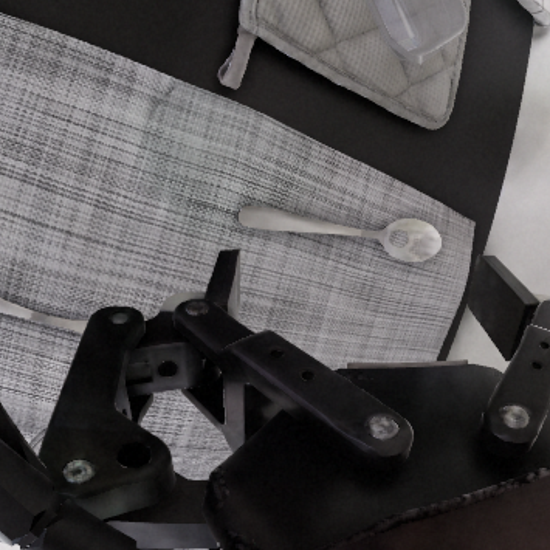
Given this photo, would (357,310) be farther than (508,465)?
Yes

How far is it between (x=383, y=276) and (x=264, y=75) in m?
0.178

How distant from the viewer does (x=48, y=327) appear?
0.240m

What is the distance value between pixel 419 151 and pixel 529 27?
258 millimetres

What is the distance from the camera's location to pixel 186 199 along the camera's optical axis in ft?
0.871

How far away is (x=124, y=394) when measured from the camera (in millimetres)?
91

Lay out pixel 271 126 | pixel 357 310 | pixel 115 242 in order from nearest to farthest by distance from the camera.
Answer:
pixel 115 242 → pixel 271 126 → pixel 357 310

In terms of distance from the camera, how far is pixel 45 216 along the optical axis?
0.743 ft

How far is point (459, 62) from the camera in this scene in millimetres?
348

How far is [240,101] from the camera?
0.884 feet

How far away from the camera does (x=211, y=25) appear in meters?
0.249

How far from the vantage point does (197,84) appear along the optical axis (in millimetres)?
254

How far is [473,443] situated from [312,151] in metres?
0.253

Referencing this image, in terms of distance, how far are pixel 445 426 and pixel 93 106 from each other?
0.231 metres

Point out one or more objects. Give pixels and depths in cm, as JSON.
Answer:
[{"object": "grey pot holder", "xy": [307, 0], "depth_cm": 26.4}, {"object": "spoon", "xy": [420, 244], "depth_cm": 35.8}]

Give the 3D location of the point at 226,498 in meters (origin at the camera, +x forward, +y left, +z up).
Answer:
(0.067, 0.007, -0.036)

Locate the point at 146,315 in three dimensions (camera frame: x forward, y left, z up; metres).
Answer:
(0.268, 0.077, -0.025)

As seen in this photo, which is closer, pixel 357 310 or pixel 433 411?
pixel 433 411
